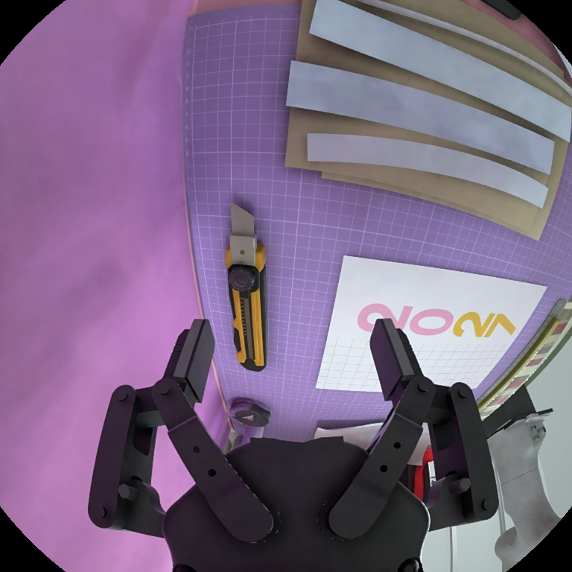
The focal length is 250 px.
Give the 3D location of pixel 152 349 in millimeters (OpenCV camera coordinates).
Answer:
(-97, 46, 159)

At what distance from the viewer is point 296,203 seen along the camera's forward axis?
17.0cm

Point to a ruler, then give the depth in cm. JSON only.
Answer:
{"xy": [500, 384], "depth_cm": 26.2}

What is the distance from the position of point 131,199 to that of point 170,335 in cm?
11.3

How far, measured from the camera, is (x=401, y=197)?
15.6 centimetres

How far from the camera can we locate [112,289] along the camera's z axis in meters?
0.113

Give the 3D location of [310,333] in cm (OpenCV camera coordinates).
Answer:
(2.5, 4.7, 24.3)

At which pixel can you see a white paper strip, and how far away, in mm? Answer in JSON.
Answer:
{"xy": [327, 89], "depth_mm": 112}

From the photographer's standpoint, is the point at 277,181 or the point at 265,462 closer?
the point at 265,462

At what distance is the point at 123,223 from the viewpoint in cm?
11.2

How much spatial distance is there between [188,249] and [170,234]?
0.100ft

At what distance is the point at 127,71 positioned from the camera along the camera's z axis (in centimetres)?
7.3

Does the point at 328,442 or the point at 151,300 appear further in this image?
the point at 151,300

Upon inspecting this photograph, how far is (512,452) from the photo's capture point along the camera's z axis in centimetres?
31.9

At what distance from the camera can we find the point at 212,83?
0.124 metres

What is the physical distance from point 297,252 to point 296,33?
0.162m

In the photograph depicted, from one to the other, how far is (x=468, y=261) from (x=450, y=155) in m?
0.095

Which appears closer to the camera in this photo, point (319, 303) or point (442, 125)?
point (442, 125)

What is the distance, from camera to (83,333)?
0.093 meters
